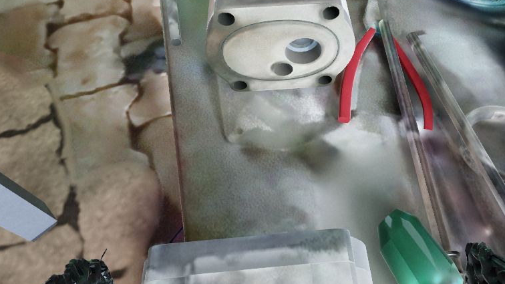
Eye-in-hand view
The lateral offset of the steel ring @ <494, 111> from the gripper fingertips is fifteen centimetres to the right.
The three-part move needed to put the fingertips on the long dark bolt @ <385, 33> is eight centimetres to the right, three centimetres up and twenty-three centimetres forward.
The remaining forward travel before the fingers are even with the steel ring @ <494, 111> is seventeen centimetres.
